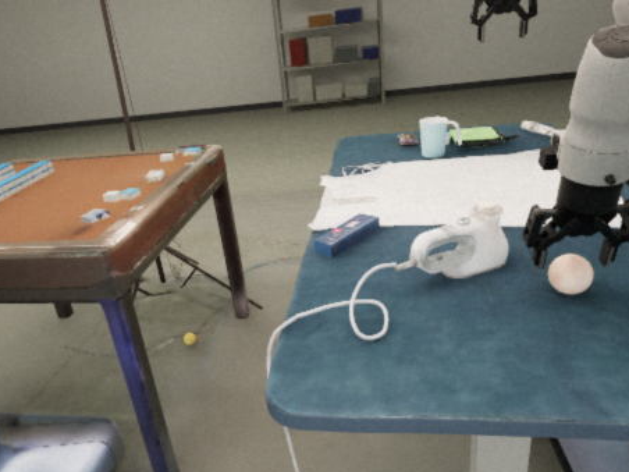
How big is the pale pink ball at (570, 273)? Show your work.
Real size ≈ 6.1 cm
Edges: (570, 253), (570, 293)
Apparent size = 293 - 253 = 40 px
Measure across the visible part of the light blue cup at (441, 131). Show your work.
Real size ≈ 11.3 cm
Edges: (441, 116), (441, 155)
Apparent size = 155 - 116 = 39 px
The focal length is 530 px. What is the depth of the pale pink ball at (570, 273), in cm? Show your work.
Distance = focal length × real size / apparent size = 530 × 6.1 / 40 = 80.8 cm
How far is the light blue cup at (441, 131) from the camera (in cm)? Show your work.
Distance = focal length × real size / apparent size = 530 × 11.3 / 39 = 153.6 cm
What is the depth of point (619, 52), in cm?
58.9
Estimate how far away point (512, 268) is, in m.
0.903
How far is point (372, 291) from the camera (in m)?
0.886
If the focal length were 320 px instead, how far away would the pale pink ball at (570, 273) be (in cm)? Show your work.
Distance = focal length × real size / apparent size = 320 × 6.1 / 40 = 48.8 cm
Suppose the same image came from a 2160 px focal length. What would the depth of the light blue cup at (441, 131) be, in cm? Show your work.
Distance = focal length × real size / apparent size = 2160 × 11.3 / 39 = 625.8 cm
